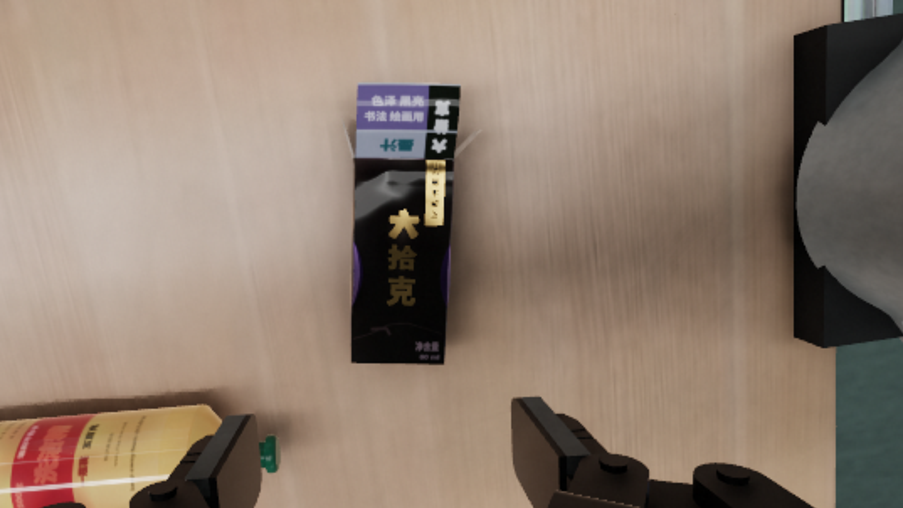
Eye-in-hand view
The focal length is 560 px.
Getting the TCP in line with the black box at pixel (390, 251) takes 1 centimetre right and 4 centimetres up.
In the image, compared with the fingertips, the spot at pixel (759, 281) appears higher.
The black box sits 28 centimetres from the camera.
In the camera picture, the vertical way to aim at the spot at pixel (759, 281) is up.
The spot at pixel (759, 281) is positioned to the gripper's right.
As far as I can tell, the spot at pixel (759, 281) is 32 centimetres from the camera.
